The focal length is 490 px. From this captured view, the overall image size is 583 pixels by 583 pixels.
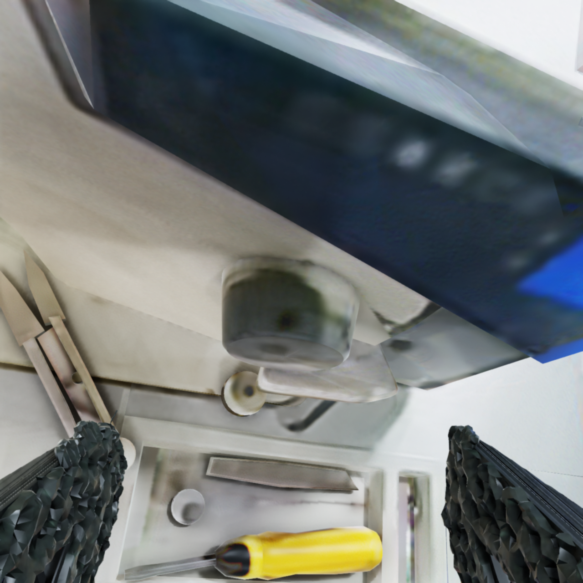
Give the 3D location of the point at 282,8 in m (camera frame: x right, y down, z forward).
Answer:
(-0.002, -0.056, 0.097)

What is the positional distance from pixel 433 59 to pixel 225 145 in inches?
1.95

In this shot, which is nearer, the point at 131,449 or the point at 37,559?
the point at 37,559

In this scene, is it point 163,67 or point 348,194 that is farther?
point 348,194

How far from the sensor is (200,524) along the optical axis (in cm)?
25.6

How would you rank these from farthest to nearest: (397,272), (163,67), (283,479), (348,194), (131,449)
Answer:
1. (283,479)
2. (131,449)
3. (397,272)
4. (348,194)
5. (163,67)

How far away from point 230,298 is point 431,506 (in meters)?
0.195

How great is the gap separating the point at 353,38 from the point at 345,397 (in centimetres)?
15.0

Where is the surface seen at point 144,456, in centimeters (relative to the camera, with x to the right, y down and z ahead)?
(-7.8, 8.7, 25.9)

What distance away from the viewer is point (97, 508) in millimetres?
88

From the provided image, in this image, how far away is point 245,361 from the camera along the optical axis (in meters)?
0.197

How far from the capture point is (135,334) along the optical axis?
10.40 inches

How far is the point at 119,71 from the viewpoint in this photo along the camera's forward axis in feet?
0.333

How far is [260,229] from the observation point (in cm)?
15.6

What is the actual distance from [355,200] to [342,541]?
20.1 centimetres

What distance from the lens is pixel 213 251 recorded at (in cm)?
17.6

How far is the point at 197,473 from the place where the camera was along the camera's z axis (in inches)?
10.42
